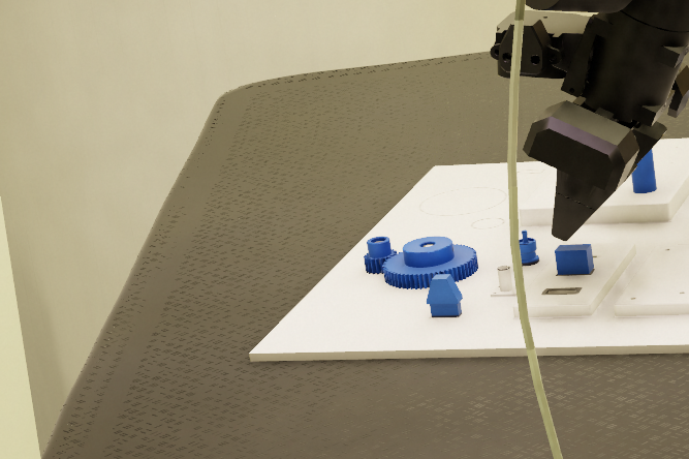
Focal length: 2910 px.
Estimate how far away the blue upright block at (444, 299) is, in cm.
185.2
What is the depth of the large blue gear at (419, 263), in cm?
193.0
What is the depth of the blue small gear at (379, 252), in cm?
204.5
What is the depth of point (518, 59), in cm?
112.9
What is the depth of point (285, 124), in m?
2.365
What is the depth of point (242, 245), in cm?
206.7
